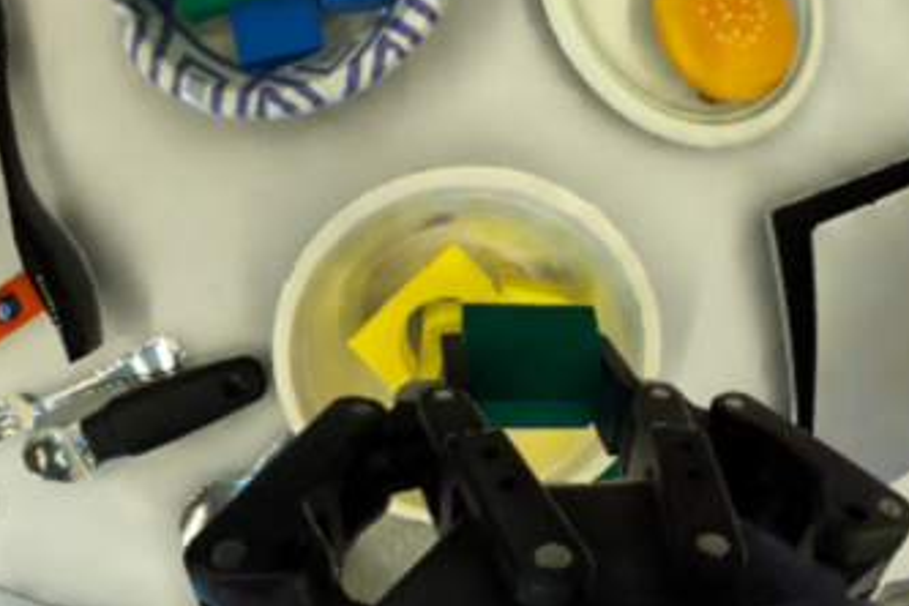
The distance separating the silver laptop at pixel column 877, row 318 from the fingertips is 8.4 inches.
